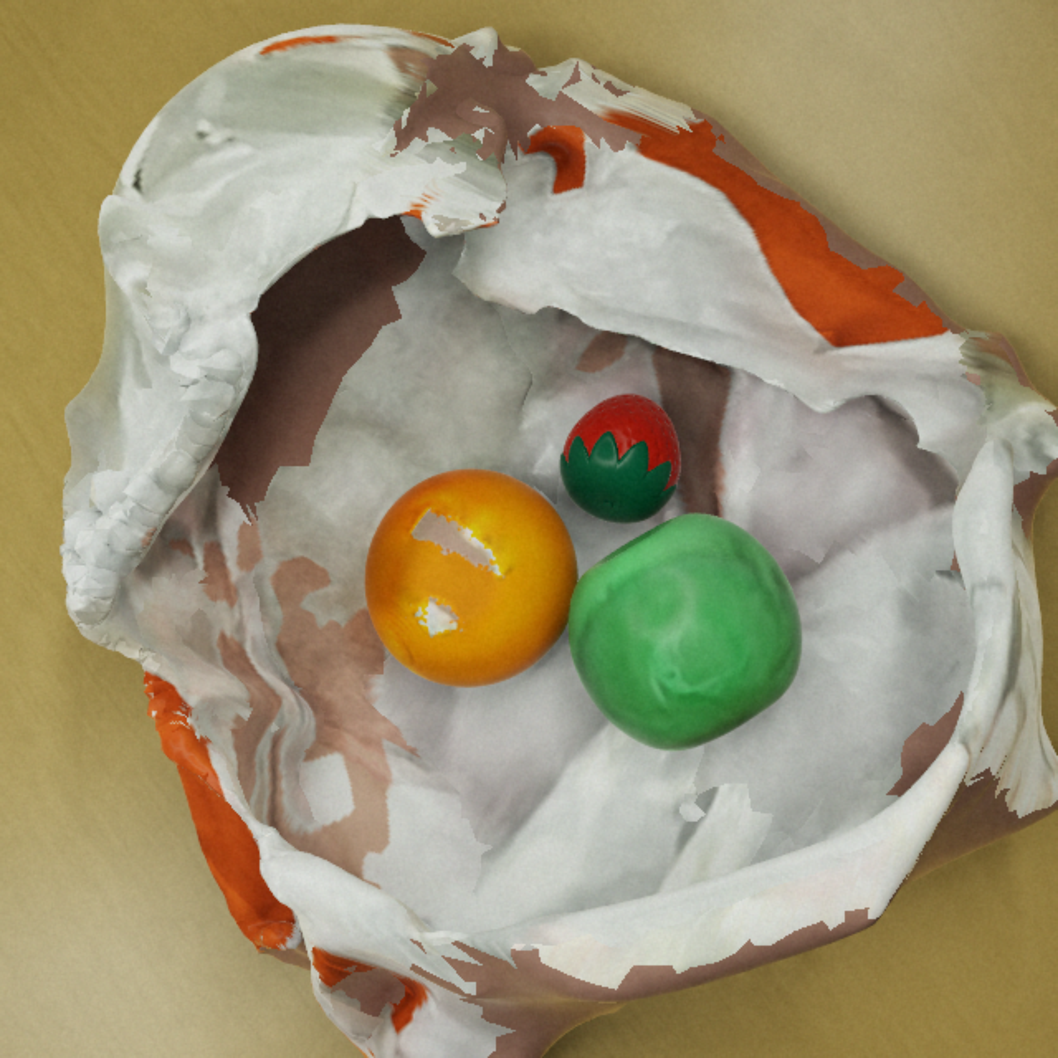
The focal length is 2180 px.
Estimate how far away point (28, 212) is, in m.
0.792
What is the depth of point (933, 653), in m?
0.759
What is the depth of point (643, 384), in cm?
77.7
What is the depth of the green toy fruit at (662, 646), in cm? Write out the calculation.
True size ≈ 7.6 cm
Edges: (586, 692), (785, 573)
Apparent size = sqrt((785 - 586)^2 + (692 - 573)^2) = 232 px
Distance = focal length * true size / apparent size = 2180 * 7.6 / 232 = 71.4 cm
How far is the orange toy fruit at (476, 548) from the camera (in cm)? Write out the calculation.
True size ≈ 7.3 cm
Edges: (444, 684), (495, 471)
Apparent size = sqrt((495 - 444)^2 + (684 - 471)^2) = 219 px
Distance = focal length * true size / apparent size = 2180 * 7.3 / 219 = 72.7 cm
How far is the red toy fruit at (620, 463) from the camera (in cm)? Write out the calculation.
True size ≈ 4.4 cm
Edges: (578, 506), (668, 416)
Apparent size = sqrt((668 - 578)^2 + (506 - 416)^2) = 127 px
Distance = focal length * true size / apparent size = 2180 * 4.4 / 127 = 75.5 cm
